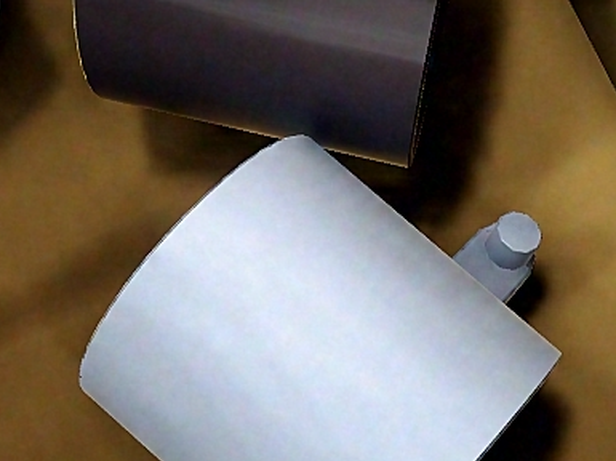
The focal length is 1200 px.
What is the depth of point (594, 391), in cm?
23.0
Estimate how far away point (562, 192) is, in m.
0.23
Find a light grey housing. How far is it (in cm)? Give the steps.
Pixel: (253, 346)
Opposite edges: (195, 204), (479, 460)
Size in pixels = √((479 − 195)² + (460 − 204)²) = 382 px
True size ≈ 5.5 cm
Distance = focal length × true size ÷ size in pixels = 1200 × 5.5 ÷ 382 = 17.3 cm
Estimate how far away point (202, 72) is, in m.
0.19
